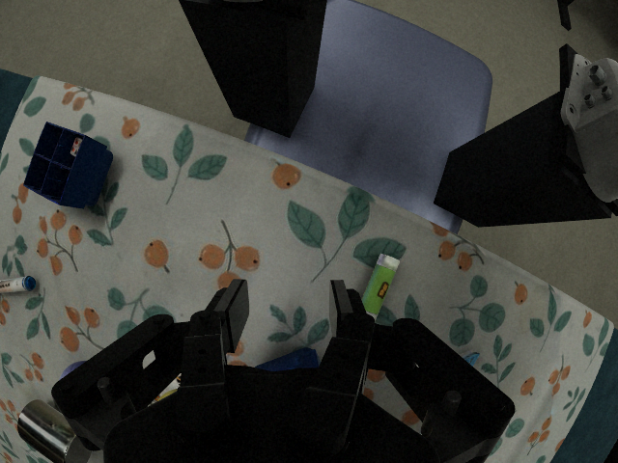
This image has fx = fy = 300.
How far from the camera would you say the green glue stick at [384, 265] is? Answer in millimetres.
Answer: 235 mm
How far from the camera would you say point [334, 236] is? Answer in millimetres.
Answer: 250 mm
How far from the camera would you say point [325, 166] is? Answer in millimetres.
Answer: 642 mm
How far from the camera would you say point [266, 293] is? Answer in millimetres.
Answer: 246 mm
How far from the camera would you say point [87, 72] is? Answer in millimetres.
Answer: 948 mm
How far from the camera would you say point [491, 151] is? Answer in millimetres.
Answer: 457 mm
